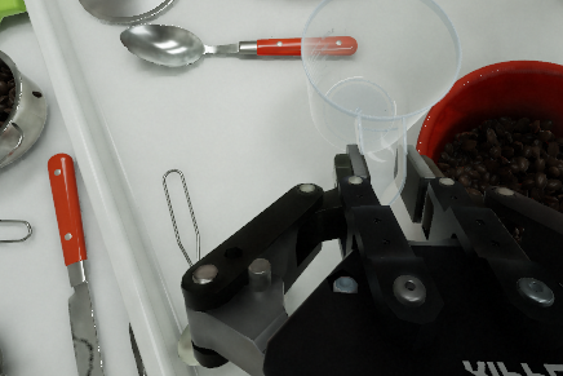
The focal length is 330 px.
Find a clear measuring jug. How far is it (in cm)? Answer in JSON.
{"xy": [375, 82], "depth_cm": 25.7}
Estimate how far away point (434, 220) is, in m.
0.12
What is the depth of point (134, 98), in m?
0.28
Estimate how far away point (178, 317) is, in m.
0.23
